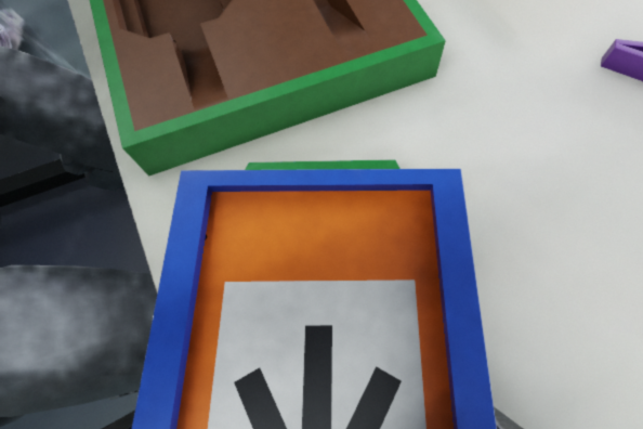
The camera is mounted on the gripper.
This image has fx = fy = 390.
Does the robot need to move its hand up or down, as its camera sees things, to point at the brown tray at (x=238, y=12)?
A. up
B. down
A
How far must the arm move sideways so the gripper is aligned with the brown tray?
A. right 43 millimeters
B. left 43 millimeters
B
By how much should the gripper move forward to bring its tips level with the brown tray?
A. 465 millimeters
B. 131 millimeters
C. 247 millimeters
B
